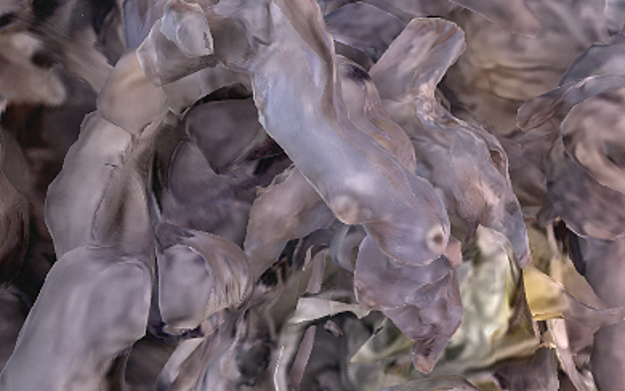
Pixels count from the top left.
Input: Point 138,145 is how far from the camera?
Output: 0.359 m
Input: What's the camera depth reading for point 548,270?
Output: 0.414 m
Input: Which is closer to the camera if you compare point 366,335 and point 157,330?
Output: Point 366,335
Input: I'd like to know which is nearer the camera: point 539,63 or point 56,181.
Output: Point 56,181
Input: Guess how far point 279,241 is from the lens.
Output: 0.418 m
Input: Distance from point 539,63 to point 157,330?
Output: 0.278 m
